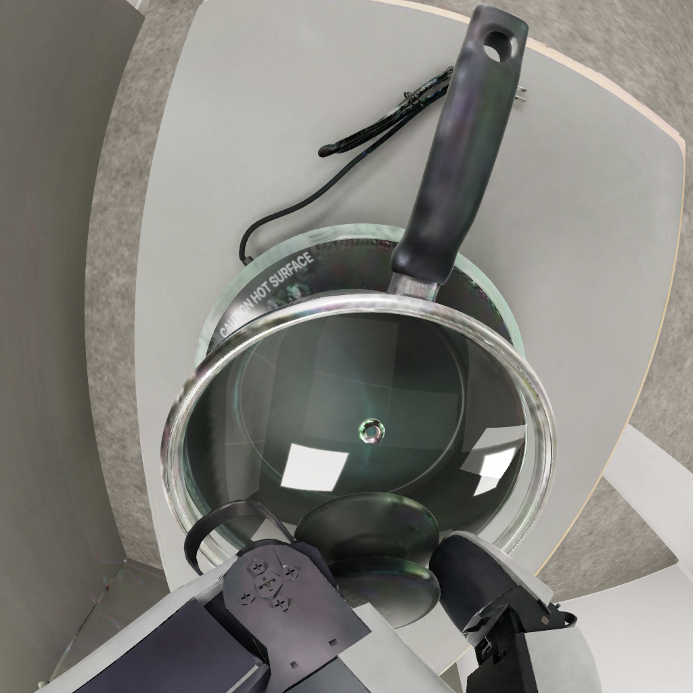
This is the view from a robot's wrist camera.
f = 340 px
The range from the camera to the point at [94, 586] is 108.6 centimeters.
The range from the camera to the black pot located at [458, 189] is 12.1 centimeters.
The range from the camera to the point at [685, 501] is 40.7 centimeters.
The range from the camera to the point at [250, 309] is 22.7 centimeters.
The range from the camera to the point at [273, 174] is 26.5 centimeters.
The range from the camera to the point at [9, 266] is 63.4 centimeters.
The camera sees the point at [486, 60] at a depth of 9.8 centimeters.
